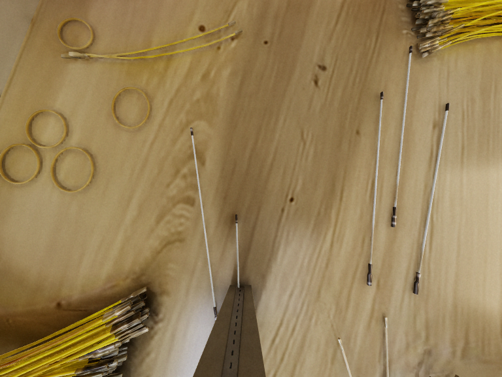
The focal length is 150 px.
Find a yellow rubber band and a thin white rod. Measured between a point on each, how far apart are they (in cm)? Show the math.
Yellow rubber band: pixel (38, 161), depth ≈ 10.1 cm
Thin white rod: pixel (370, 275), depth ≈ 9.4 cm
Offset across the image ≈ 23.7 cm
Depth offset = 10.1 − 9.4 = 0.7 cm
Distance = √(offset across the image² + depth offset²) = √(23.7² + 0.7²) = 23.7 cm
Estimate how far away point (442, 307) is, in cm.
9.5
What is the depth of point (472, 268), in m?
0.10
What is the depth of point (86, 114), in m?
0.11
